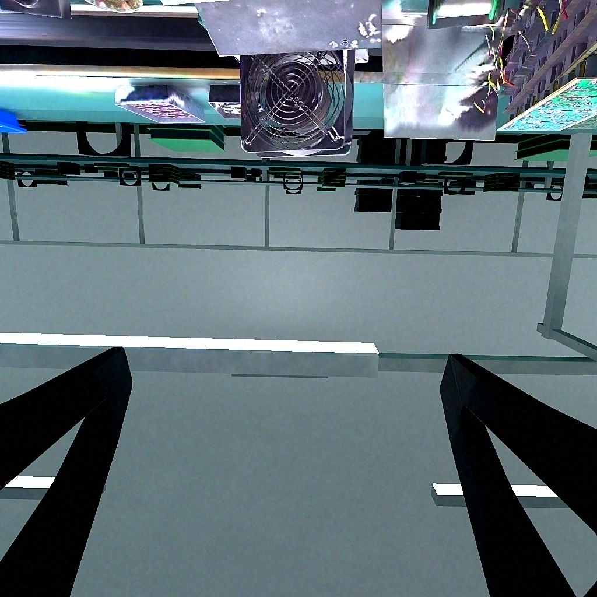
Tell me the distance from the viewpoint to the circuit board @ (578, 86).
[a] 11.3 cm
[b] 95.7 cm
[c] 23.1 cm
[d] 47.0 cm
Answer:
d
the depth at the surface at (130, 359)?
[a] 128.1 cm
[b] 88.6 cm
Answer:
b
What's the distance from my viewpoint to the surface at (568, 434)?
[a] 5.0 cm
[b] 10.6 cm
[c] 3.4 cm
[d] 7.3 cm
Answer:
d
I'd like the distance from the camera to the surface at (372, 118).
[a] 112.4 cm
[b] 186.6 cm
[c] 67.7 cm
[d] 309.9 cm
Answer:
a
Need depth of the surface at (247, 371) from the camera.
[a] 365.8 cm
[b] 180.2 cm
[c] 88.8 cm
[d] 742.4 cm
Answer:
c
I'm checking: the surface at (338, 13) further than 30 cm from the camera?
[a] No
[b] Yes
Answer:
b
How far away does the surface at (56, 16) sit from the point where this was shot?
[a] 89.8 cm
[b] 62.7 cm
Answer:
b
